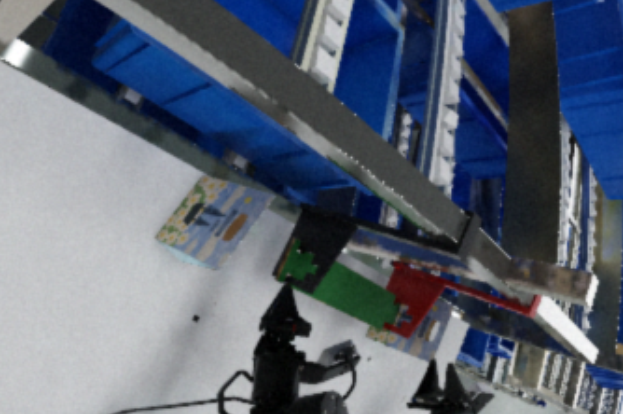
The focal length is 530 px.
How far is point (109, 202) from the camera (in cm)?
70.2
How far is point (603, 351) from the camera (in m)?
1.045
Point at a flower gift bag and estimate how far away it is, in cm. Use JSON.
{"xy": [211, 241], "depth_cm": 67.4}
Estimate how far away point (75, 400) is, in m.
0.712
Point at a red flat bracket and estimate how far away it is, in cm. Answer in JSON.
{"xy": [426, 288], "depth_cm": 91.1}
